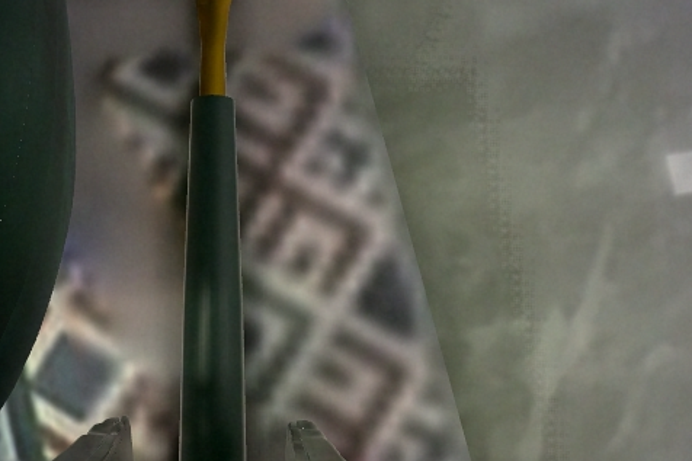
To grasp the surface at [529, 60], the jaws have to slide right.
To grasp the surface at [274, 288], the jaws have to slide right.
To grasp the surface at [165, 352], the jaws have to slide left.
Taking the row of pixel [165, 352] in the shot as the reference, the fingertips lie below it.
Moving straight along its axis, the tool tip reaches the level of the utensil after 2.4 centimetres.
